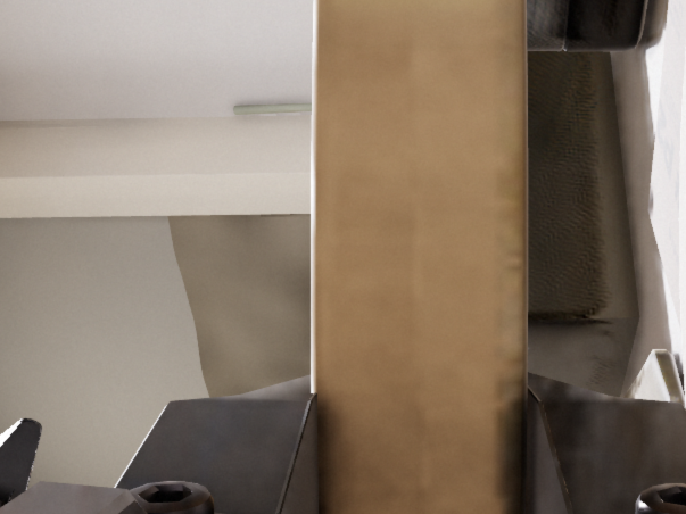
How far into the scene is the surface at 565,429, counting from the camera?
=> approx. 10.5 centimetres
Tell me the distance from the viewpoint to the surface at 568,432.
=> approx. 10.4 centimetres
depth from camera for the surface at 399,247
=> approx. 11.7 centimetres
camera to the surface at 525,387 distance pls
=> approx. 11.9 centimetres
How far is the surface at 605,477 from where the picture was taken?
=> approx. 9.4 centimetres
